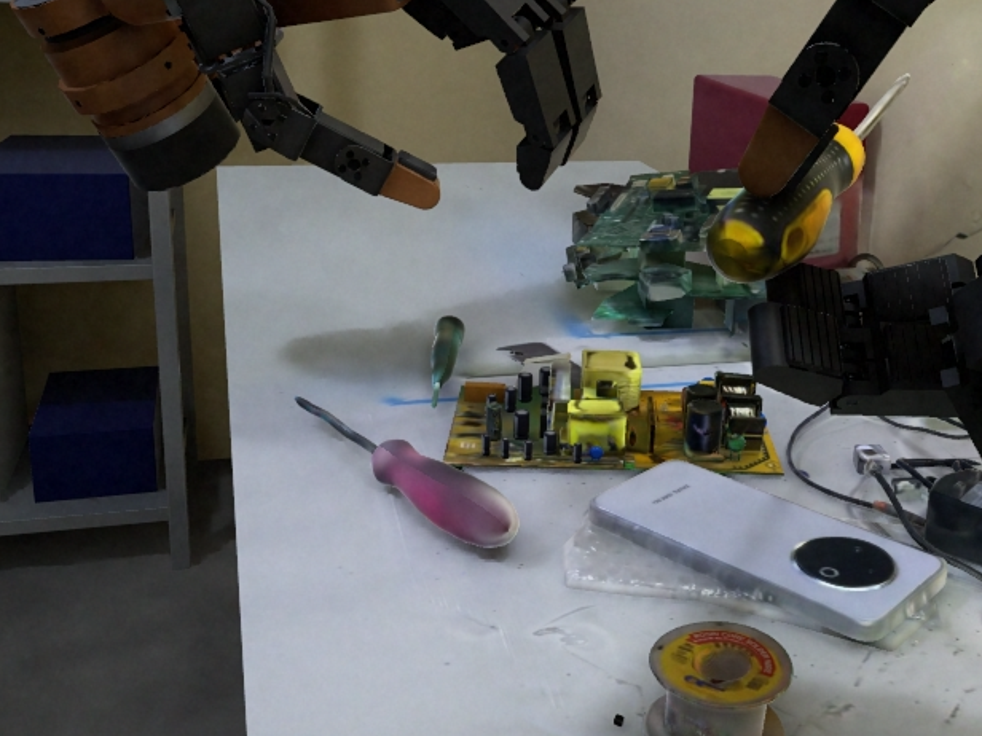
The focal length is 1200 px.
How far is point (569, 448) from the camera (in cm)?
71.0
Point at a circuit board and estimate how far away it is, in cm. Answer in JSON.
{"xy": [609, 399], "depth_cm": 74.4}
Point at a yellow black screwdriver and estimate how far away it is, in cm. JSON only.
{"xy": [788, 225], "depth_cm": 37.5}
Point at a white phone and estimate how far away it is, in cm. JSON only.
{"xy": [697, 507], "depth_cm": 63.2}
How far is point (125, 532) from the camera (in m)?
2.119
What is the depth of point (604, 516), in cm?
62.3
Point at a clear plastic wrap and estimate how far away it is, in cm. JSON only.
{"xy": [625, 559], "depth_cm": 59.6}
